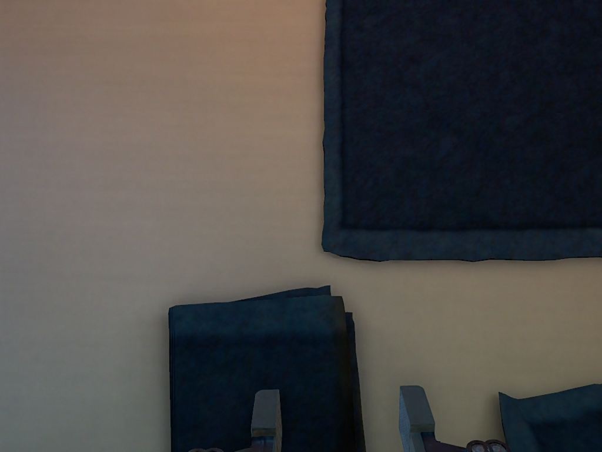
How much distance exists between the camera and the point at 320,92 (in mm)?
264

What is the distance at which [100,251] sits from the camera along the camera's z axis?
0.239 metres

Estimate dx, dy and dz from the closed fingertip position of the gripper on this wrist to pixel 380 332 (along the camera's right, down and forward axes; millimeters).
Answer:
(21, -17, 52)

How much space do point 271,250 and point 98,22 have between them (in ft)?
0.548

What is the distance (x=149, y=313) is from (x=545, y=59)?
0.235 metres

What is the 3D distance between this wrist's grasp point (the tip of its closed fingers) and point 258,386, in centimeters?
3.7

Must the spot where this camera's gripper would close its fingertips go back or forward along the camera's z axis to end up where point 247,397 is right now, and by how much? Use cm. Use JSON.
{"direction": "forward", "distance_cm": 2.2}

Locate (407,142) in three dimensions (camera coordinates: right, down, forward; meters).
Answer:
(0.053, -0.041, 0.249)

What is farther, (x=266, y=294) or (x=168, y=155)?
(x=168, y=155)

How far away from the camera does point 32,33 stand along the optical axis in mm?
283

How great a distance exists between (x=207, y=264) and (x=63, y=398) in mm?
83

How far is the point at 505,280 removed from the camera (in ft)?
0.749

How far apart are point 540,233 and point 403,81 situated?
0.101 m

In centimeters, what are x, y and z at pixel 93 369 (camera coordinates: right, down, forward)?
(-9.1, 6.3, 22.1)

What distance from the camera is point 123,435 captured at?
0.212 meters

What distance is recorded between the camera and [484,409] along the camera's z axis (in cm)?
21.1

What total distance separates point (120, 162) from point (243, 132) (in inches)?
2.50

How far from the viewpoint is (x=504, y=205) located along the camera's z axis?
236mm

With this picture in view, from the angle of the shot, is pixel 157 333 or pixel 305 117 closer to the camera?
pixel 157 333

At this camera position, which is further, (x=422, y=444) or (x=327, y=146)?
(x=327, y=146)

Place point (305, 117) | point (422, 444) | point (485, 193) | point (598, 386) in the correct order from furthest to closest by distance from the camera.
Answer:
point (305, 117) > point (485, 193) > point (598, 386) > point (422, 444)

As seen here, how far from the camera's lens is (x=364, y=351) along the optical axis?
22.0 cm

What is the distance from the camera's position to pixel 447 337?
0.221 metres

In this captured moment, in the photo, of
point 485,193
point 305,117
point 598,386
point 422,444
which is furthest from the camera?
point 305,117

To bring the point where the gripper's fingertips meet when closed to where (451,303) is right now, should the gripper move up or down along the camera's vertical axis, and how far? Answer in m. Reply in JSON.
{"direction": "up", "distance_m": 0.029}

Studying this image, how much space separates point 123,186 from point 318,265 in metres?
0.104

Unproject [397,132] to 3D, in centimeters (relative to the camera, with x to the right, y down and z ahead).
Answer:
(4.8, -4.7, 25.1)
